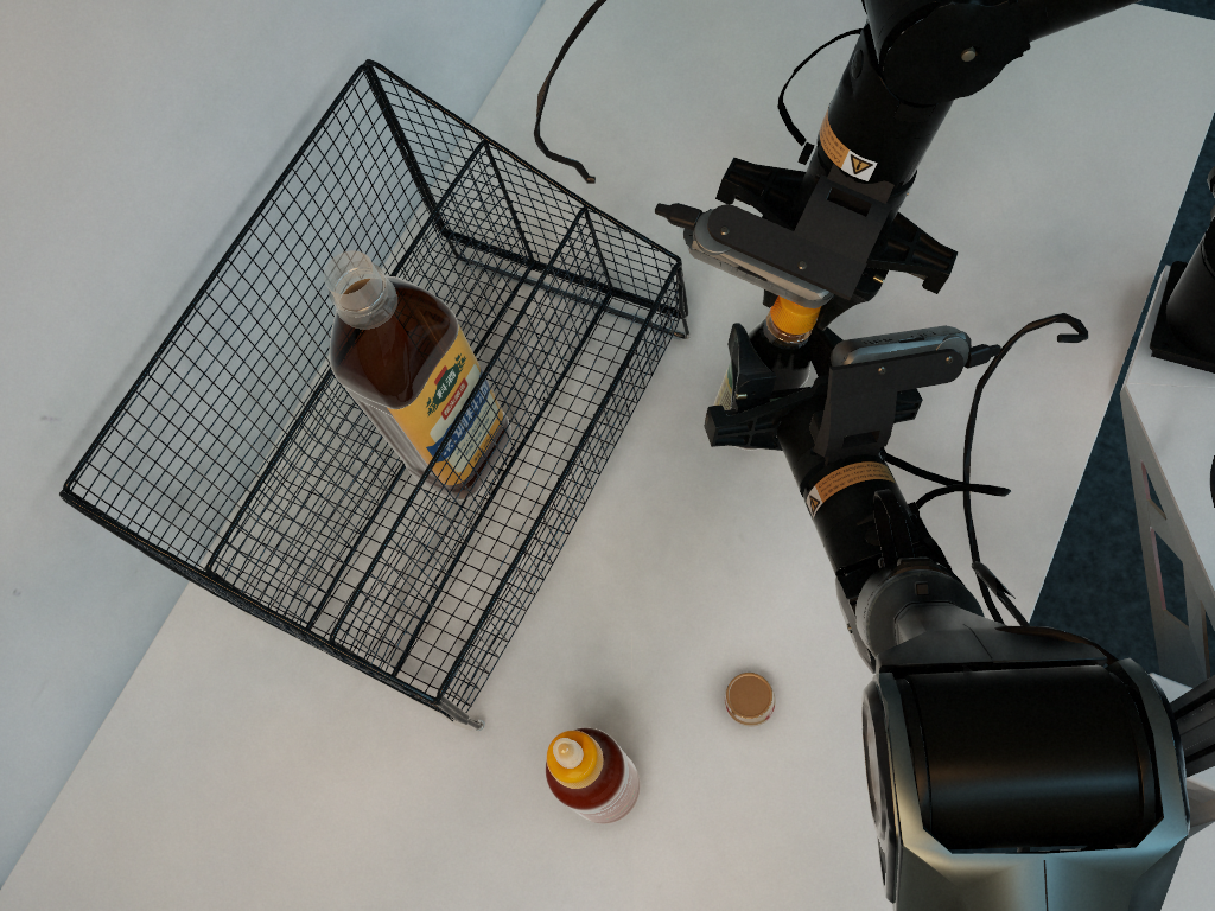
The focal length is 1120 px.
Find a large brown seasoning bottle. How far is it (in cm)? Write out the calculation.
Location: (405, 345)
Opposite edges: (347, 391), (450, 310)
Size in the image = √((450 − 347)² + (391 − 310)²) = 131 px
True size ≈ 8.3 cm
Depth = focal length × true size ÷ size in the image = 1120 × 8.3 ÷ 131 = 71.0 cm
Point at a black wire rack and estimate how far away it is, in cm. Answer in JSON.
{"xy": [77, 503], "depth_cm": 65.7}
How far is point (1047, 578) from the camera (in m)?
1.54
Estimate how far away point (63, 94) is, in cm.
62.4
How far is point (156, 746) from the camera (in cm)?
83.9
